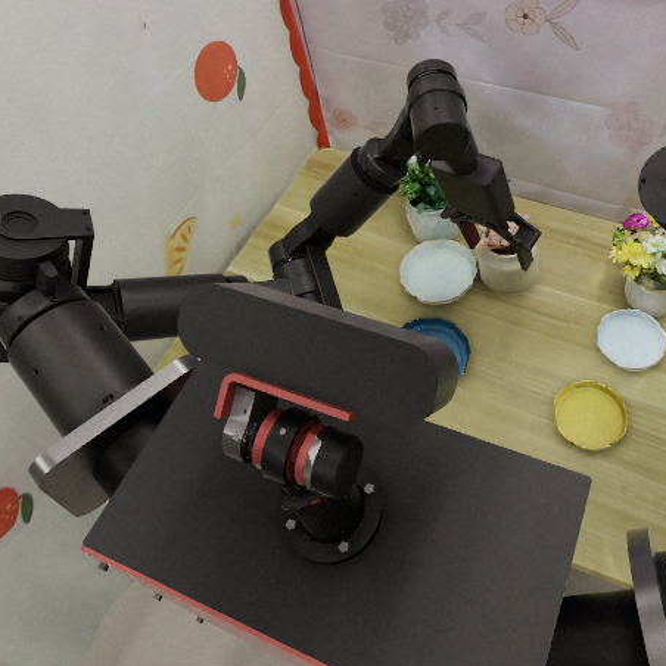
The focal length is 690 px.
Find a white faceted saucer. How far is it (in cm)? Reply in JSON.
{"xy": [425, 271], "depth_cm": 124.7}
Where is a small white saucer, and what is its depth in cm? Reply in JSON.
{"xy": [634, 348], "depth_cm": 110.4}
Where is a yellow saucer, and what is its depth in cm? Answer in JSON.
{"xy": [579, 404], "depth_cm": 105.6}
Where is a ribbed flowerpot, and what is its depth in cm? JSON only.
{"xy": [654, 286], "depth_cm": 110.1}
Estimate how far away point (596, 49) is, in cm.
104.3
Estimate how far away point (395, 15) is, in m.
1.150
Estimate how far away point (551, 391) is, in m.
1.078
